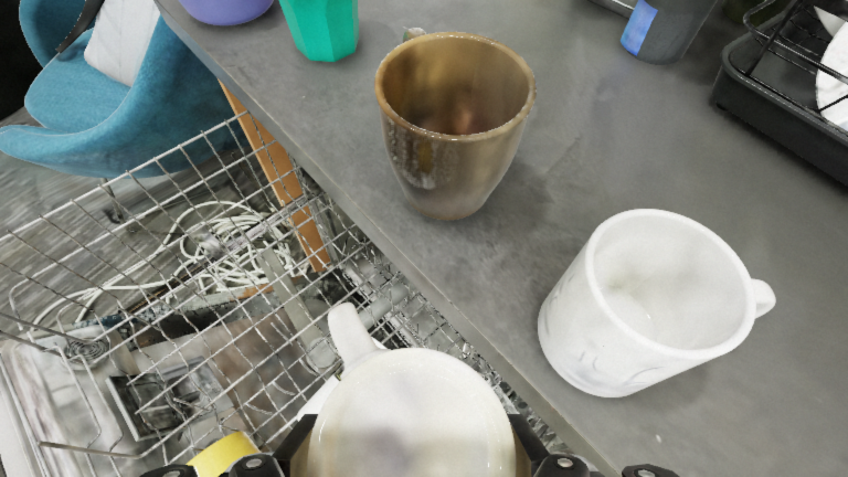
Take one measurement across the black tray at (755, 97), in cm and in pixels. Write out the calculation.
Physical size ≈ 13.7 cm
Endpoints: (719, 53), (832, 176)
Size in pixels = √((832 - 719)² + (176 - 53)²) = 167 px
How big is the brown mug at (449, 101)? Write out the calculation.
Physical size ≈ 12.5 cm
Endpoints: (411, 206), (474, 34)
Size in pixels = √((474 - 411)² + (206 - 34)²) = 183 px
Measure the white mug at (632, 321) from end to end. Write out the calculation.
Physical size ≈ 11.7 cm
Endpoints: (572, 384), (717, 235)
Size in pixels = √((717 - 572)² + (384 - 235)²) = 208 px
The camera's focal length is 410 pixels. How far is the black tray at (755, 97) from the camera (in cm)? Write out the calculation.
Distance from the camera = focal length × physical size / size in pixels = 410 × 13.7 / 167 = 33.6 cm
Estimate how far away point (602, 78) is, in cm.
41.7
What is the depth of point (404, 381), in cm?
13.6
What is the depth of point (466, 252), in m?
0.314
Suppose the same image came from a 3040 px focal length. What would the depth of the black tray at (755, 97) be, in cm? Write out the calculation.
Distance from the camera = focal length × physical size / size in pixels = 3040 × 13.7 / 167 = 249.4 cm
